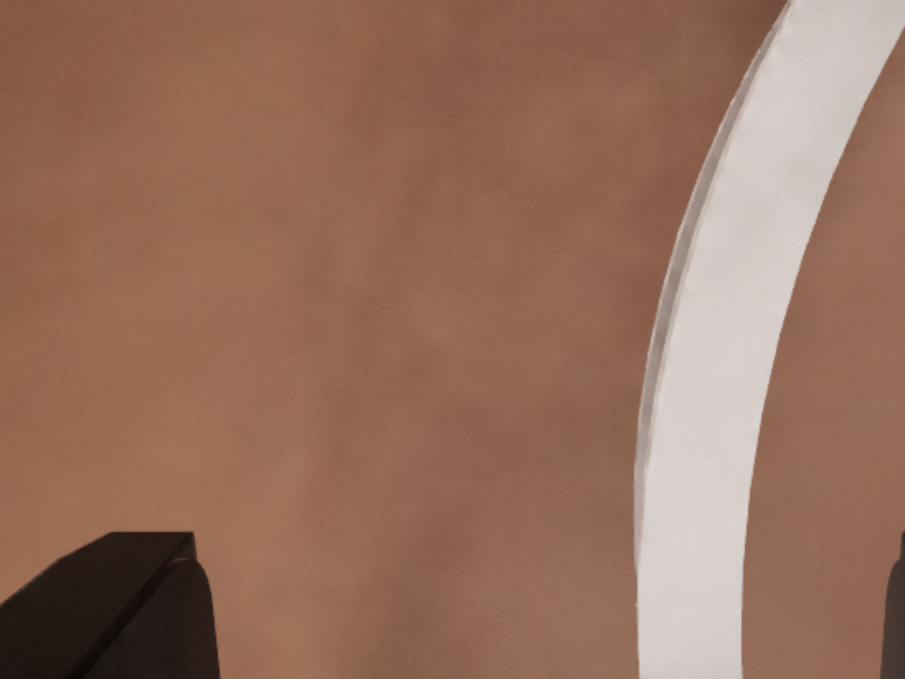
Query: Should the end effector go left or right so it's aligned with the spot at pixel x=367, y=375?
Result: Left.
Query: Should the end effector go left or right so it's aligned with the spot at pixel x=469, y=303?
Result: Left.
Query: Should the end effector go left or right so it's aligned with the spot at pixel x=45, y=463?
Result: Left.
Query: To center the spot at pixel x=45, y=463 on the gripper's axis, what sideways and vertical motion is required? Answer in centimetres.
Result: Left: 11.2 centimetres, down: 4.3 centimetres.
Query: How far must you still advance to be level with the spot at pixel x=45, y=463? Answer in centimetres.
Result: 14.9 centimetres.
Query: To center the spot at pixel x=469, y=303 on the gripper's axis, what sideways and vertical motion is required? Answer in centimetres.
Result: Left: 2.5 centimetres, down: 1.1 centimetres.
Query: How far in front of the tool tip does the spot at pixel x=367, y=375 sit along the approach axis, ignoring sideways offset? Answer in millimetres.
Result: 152 millimetres.
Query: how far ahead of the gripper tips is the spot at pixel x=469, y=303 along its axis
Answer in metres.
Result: 0.154 metres.
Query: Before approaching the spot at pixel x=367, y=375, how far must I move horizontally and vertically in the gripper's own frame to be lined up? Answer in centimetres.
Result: Left: 4.6 centimetres, down: 2.5 centimetres.
